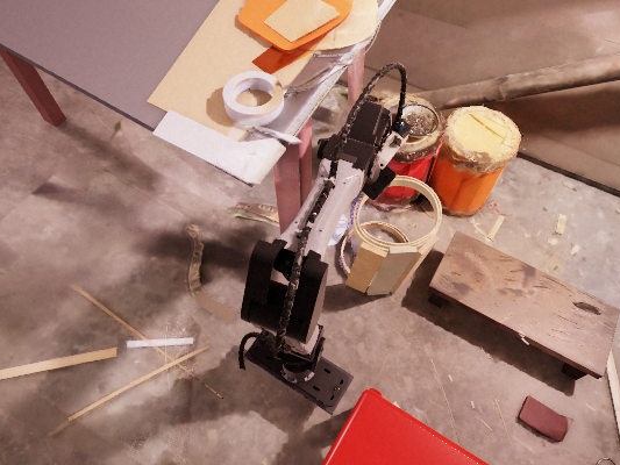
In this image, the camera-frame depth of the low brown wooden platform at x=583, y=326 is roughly 101 cm.
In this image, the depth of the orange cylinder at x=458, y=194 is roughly 119 cm.
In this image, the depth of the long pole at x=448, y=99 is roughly 126 cm.
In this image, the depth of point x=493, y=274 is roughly 107 cm.
